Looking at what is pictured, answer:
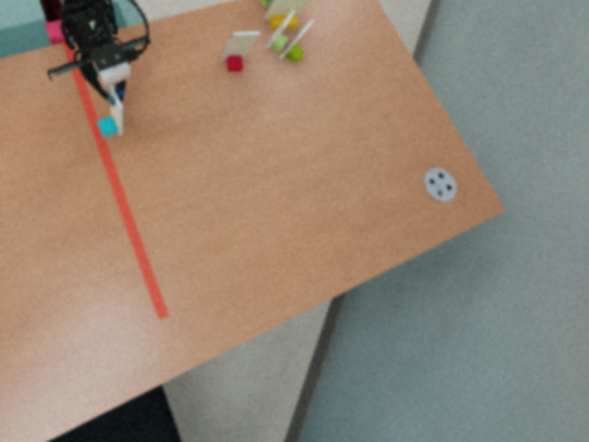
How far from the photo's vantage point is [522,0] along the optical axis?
4.930 ft

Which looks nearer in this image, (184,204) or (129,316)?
(129,316)

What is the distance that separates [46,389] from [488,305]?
99.0cm

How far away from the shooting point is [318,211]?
0.850 meters

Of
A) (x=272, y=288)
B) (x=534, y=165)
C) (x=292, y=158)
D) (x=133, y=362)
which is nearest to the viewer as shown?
(x=133, y=362)

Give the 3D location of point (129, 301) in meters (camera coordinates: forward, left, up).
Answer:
(0.662, 0.313, -0.149)

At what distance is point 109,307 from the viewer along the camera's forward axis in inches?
25.41

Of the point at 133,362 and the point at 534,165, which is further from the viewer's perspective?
the point at 534,165

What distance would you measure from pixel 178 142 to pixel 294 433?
1.176 m

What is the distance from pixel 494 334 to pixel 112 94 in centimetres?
98.9

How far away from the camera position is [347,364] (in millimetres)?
1449

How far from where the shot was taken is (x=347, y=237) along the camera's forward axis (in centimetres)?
87.2

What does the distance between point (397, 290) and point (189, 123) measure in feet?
3.024

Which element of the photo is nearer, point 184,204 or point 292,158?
point 184,204

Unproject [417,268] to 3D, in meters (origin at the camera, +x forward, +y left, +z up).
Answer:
(1.367, -0.327, -0.118)

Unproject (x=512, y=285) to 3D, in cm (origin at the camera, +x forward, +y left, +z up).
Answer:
(108.9, -44.9, -11.7)

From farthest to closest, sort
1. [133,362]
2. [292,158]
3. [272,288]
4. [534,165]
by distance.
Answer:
[534,165]
[292,158]
[272,288]
[133,362]

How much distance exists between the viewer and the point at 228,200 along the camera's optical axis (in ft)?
2.507

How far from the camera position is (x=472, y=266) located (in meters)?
1.201

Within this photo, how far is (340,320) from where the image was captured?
1.588 m

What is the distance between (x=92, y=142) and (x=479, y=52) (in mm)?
1514

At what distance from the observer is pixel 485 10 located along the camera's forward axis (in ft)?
5.500

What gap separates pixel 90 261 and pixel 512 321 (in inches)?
36.15
